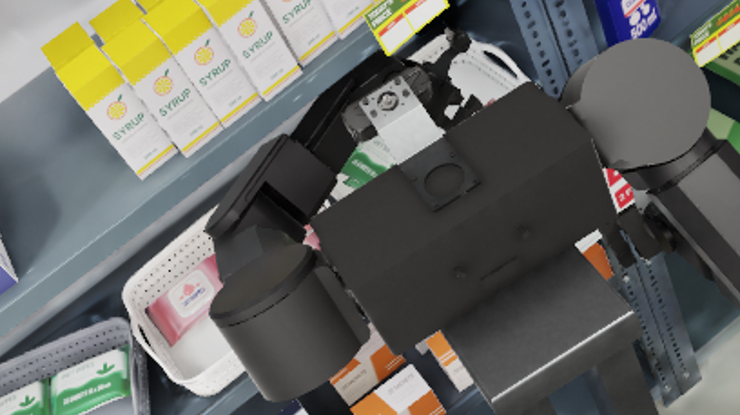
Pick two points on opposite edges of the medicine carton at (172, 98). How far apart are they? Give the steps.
Actual span ~ 17.3 cm
Opposite edges: (121, 32), (206, 142)
Span in the image = sqrt((206 - 121)**2 + (142 - 32)**2) = 139 px
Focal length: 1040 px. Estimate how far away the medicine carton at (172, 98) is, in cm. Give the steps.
Depth = focal length * actual span / span in the image = 1040 * 17.3 / 139 = 129.4 cm
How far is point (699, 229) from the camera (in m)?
0.981
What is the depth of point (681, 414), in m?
2.087
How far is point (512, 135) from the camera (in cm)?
98.2
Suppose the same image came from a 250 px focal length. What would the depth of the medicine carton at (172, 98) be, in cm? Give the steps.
Depth = focal length * actual span / span in the image = 250 * 17.3 / 139 = 31.1 cm
